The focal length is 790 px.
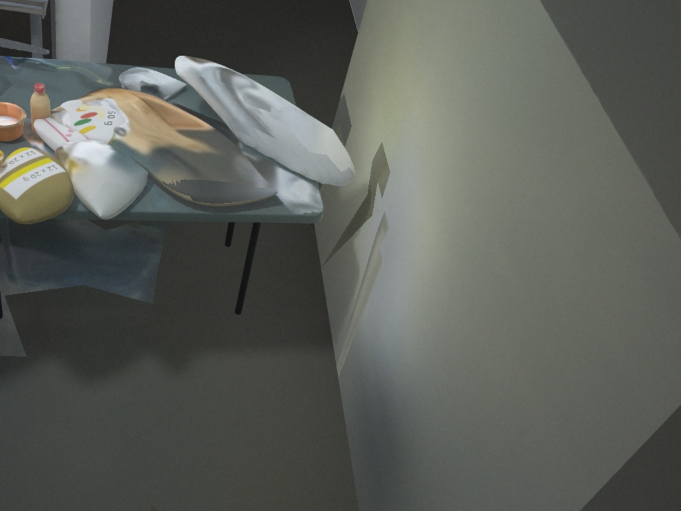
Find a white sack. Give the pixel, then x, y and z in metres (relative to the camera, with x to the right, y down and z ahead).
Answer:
[292, 125], at (-0.147, -0.397, 2.415)

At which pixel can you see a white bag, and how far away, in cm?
[98,170], 222.0 cm

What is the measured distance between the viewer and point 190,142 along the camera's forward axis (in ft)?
7.92

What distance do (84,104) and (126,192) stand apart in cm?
39.8

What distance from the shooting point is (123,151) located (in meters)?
2.35

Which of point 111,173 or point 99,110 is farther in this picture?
point 99,110

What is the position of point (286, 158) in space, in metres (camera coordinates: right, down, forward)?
(-0.171, -0.308, 2.499)

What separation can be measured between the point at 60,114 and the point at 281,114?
0.67 m

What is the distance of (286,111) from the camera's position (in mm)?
2413

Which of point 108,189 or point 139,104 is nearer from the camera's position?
point 108,189

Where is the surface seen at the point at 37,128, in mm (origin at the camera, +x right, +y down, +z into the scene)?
(-893, -375, 2334)

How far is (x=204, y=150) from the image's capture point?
7.886 feet

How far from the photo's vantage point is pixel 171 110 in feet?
8.21

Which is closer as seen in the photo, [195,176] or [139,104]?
[195,176]

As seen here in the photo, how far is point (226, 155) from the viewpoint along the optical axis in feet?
7.94

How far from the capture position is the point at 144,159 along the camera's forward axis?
2.33m

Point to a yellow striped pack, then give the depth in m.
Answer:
(38, 192), 2.125 m

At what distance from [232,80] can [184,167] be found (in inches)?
12.61

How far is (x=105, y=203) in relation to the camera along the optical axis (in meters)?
2.17

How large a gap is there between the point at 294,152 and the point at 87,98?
66.9 cm
